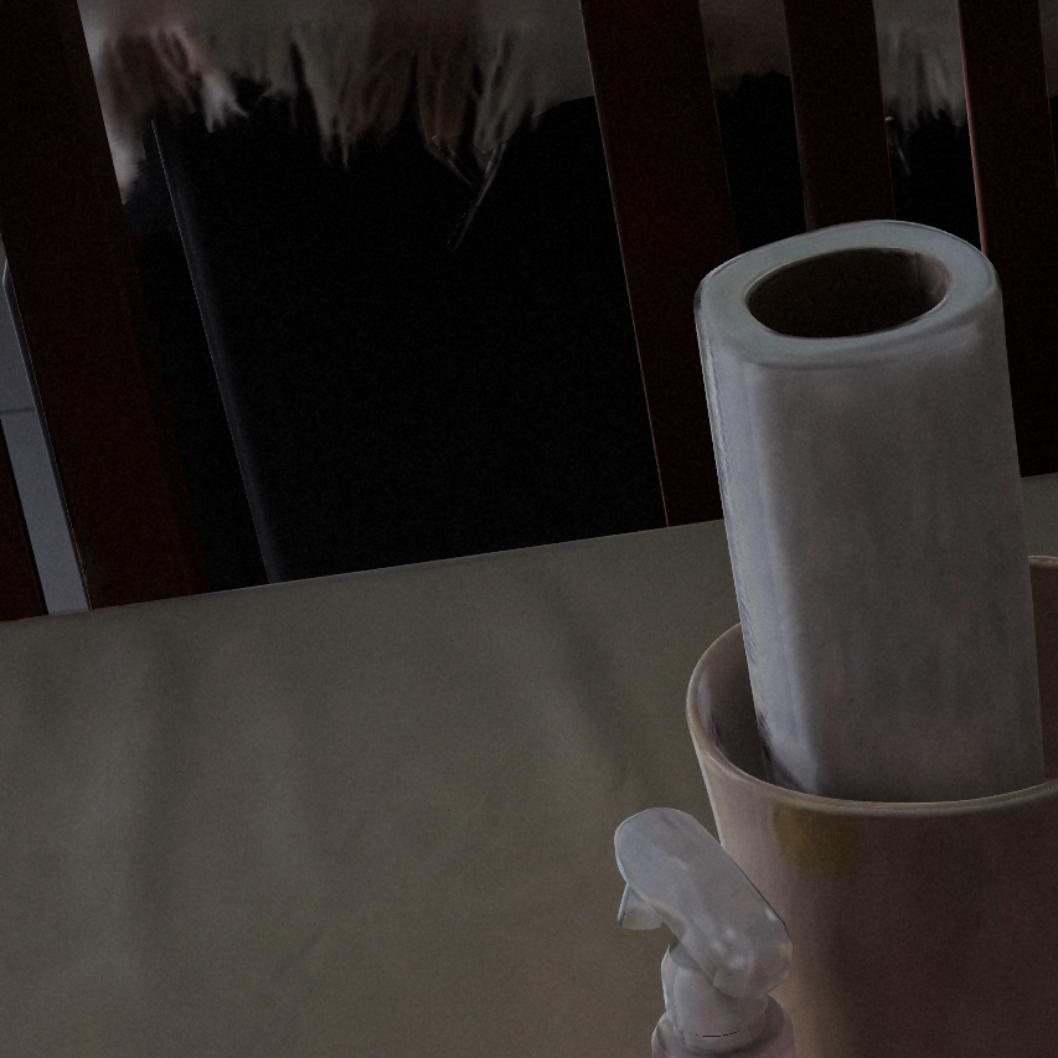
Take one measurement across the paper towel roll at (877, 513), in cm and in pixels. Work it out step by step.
Physical size ≈ 7.0 cm
Opposite edges: (725, 529), (1023, 499)
Size in pixels = √((1023 - 725)² + (529 - 499)²) = 300 px
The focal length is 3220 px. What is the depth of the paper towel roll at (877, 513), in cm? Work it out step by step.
Distance = focal length × physical size / size in pixels = 3220 × 7.0 / 300 = 75.1 cm
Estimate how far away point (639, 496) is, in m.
1.94
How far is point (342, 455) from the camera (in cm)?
189.4
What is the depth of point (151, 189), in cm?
188.3
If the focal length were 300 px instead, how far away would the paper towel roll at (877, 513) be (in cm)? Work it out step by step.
Distance = focal length × physical size / size in pixels = 300 × 7.0 / 300 = 7.0 cm
